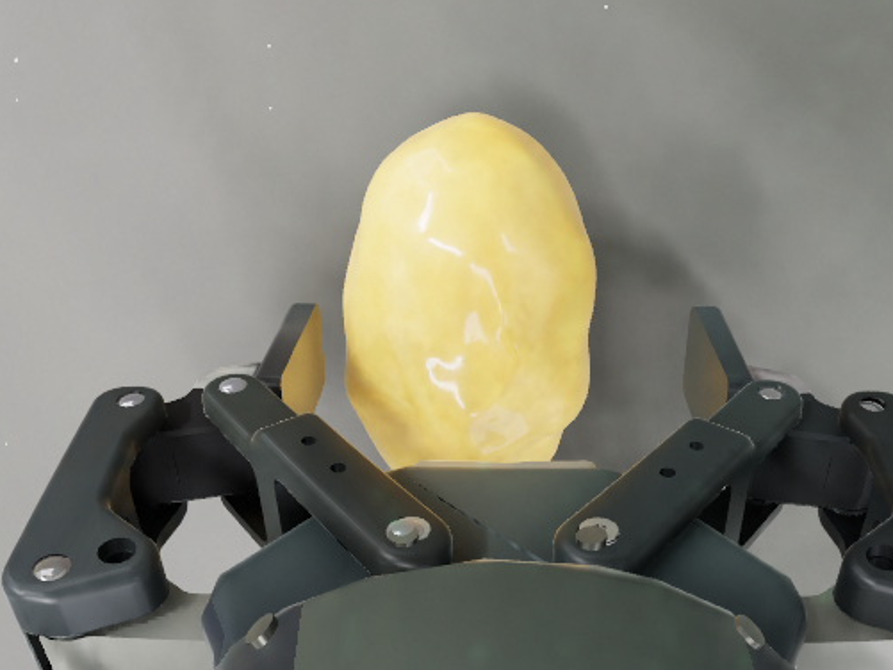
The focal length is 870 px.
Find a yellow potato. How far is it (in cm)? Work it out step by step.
Pixel: (450, 357)
Opposite edges: (344, 291), (595, 291)
Apparent size = 595 - 344 = 251 px
Physical size: about 5.5 cm
Distance = focal length * physical size / apparent size = 870 * 5.5 / 251 = 19.1 cm
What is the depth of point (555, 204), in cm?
18.4
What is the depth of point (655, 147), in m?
0.253
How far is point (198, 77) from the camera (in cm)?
25.4
